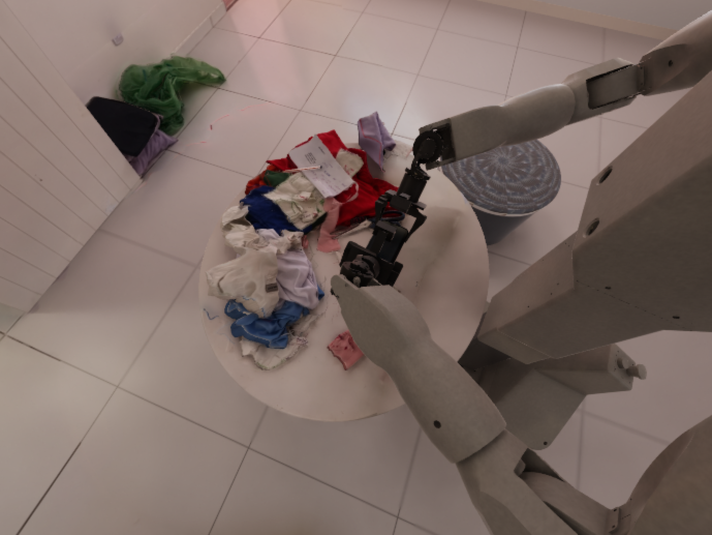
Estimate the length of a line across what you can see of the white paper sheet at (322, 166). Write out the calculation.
Real span ≈ 10.4 cm
Opposite edges: (308, 178), (333, 158)
Span in pixels = √((333 - 308)² + (178 - 158)²) = 32 px
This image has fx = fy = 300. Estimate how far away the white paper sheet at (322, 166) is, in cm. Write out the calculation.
Depth = focal length × real span / span in pixels = 300 × 10.4 / 32 = 97.5 cm
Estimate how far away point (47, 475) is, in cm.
121.9
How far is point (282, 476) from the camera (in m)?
1.231
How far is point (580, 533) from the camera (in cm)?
31.9
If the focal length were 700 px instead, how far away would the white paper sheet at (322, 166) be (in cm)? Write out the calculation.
Depth = focal length × real span / span in pixels = 700 × 10.4 / 32 = 227.5 cm
